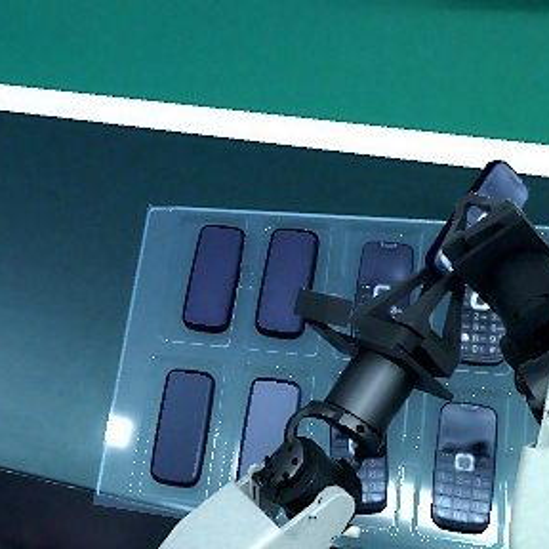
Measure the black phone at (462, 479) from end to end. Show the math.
Physical size ≈ 12.2 cm
Opposite edges: (458, 533), (470, 402)
Apparent size = √((470 - 458)² + (533 - 402)²) = 132 px
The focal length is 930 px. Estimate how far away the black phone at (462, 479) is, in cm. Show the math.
Depth = focal length · physical size / apparent size = 930 · 12.2 / 132 = 86.0 cm
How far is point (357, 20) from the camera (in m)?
1.078
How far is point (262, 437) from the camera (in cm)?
92.5
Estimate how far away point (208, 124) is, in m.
1.083
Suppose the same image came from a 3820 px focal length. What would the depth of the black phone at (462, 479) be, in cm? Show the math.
Depth = focal length · physical size / apparent size = 3820 · 12.2 / 132 = 353.1 cm
